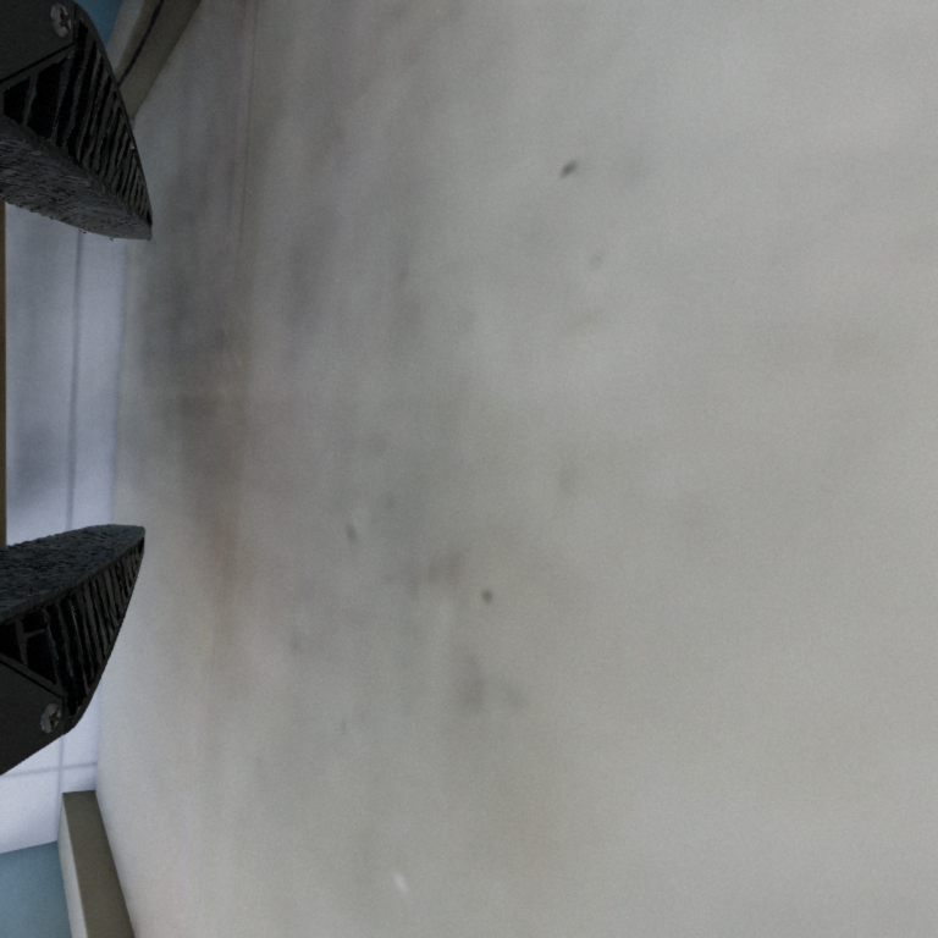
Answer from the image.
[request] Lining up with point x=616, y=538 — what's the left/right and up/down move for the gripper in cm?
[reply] 11.1 cm right; 3.8 cm down
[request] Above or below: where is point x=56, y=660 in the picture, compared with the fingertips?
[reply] Below
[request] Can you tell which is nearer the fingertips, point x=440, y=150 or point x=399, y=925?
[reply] Point x=440, y=150
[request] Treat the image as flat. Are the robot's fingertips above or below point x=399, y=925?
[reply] Above
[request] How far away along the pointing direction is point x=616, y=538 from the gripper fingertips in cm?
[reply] Approx. 2.0 cm
